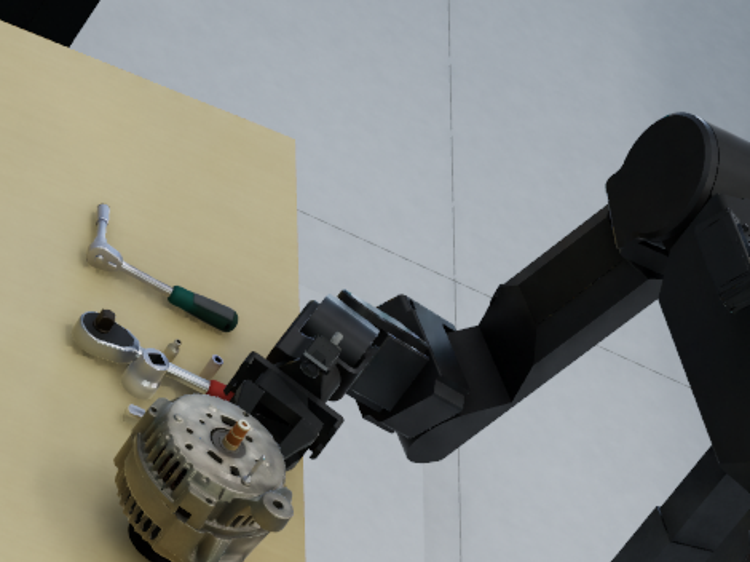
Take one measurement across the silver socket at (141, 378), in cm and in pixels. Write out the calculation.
True size ≈ 4.6 cm
Edges: (131, 394), (160, 352)
Size in pixels = √((160 - 131)² + (394 - 352)²) = 51 px
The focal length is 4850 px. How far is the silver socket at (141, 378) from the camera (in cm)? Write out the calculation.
Distance from the camera = focal length × true size / size in pixels = 4850 × 4.6 / 51 = 437.5 cm
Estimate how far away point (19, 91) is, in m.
4.532
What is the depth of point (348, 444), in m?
5.717
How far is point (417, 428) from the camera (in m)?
4.528
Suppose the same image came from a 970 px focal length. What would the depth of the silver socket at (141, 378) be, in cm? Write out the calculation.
Distance from the camera = focal length × true size / size in pixels = 970 × 4.6 / 51 = 87.5 cm
